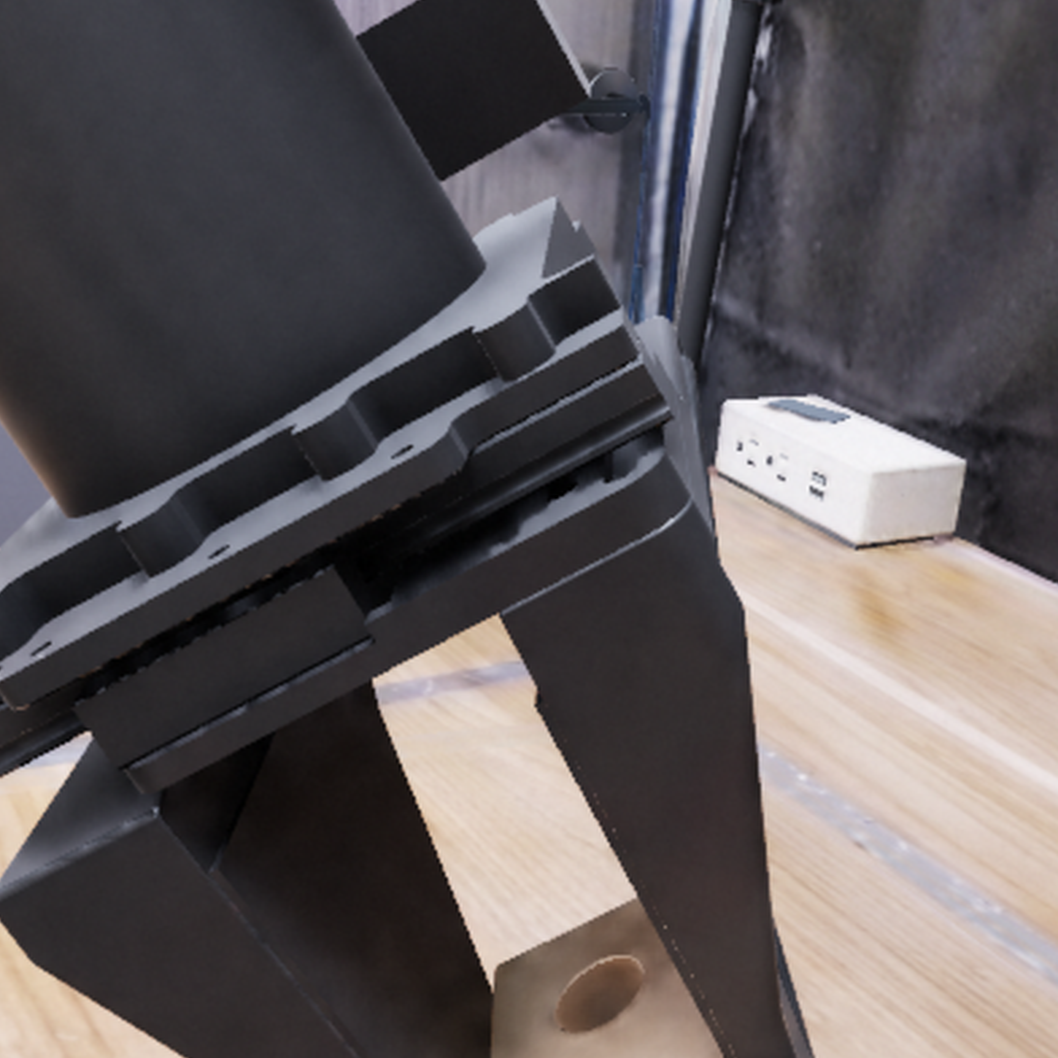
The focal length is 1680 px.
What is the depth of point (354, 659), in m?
0.155
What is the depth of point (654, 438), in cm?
16.0
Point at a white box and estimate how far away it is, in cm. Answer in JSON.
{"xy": [883, 506], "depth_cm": 90.8}
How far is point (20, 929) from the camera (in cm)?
16.4
